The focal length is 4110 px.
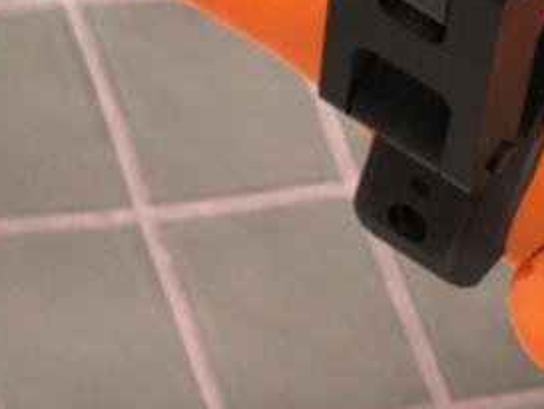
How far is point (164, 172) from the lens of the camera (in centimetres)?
69.9

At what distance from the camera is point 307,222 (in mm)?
699

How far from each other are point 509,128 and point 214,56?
0.19 meters

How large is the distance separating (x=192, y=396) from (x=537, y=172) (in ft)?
0.38

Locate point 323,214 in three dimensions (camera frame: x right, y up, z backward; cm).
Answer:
(0.9, -0.2, -70.0)

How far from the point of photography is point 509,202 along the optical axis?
22.46 inches

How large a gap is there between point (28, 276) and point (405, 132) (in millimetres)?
156

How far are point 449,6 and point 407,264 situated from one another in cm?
19.9

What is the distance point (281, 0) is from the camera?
594mm

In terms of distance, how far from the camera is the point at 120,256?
686 mm

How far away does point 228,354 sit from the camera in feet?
2.22

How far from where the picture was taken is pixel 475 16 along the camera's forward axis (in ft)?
1.63

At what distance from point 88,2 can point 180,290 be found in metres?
0.06

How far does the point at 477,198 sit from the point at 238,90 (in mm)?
150

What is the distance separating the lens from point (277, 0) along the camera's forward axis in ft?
1.95

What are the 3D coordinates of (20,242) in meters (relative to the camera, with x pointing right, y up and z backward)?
(-0.042, -0.006, -0.682)

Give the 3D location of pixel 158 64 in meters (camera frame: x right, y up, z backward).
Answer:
(-0.020, 0.024, -0.714)

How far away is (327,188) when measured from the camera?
70.4 cm
